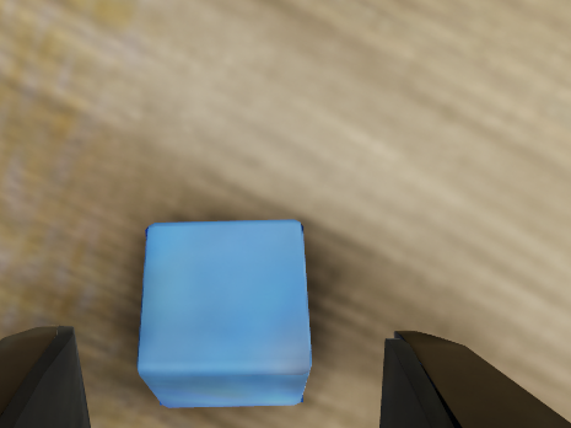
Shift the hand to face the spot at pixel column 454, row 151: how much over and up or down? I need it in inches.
The move is 1.6 inches right and 1.6 inches up.

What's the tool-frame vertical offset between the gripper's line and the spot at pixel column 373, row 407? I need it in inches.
The spot at pixel column 373, row 407 is 0.6 inches down.

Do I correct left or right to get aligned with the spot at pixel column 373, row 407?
From what I can see, right.

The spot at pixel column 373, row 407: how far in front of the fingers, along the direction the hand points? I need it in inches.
0.8 inches in the pointing direction.

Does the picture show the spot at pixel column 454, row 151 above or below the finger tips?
The spot at pixel column 454, row 151 appears above the finger tips in the picture.

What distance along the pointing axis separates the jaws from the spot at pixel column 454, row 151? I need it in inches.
0.7 inches along the approach axis.

